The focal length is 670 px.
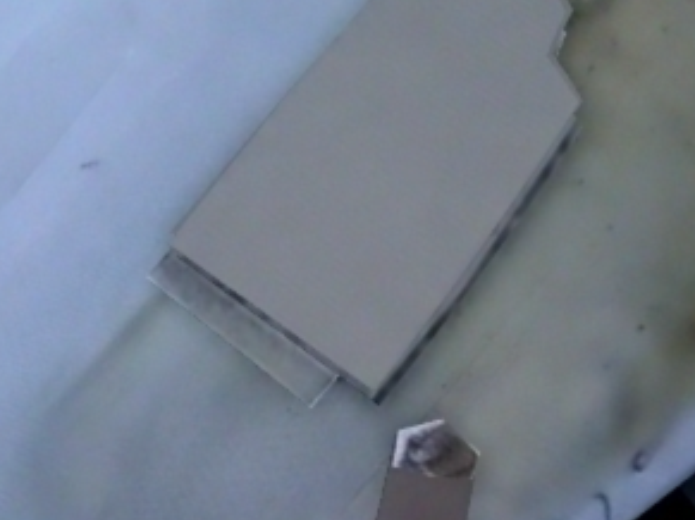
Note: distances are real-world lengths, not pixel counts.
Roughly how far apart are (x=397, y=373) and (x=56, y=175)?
12.6cm

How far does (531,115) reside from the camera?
0.790ft

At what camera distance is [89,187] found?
0.211 meters

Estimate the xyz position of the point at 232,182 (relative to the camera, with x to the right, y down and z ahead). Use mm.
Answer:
(-38, -24, 215)

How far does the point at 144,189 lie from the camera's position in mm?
214

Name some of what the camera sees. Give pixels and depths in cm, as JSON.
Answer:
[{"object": "beige cardboard template", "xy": [357, 239], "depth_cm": 21.7}]

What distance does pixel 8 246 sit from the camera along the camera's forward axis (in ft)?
0.654

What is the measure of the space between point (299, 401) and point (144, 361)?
0.162ft

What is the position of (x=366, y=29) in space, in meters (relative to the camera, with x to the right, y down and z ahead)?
(0.002, -0.073, 0.240)

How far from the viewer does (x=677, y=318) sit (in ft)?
0.768

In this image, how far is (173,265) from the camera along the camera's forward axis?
0.677 ft

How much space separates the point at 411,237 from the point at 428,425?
0.058 m

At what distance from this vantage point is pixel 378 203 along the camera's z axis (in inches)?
8.73

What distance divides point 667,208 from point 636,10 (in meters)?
0.069

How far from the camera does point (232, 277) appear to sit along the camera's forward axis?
0.673ft
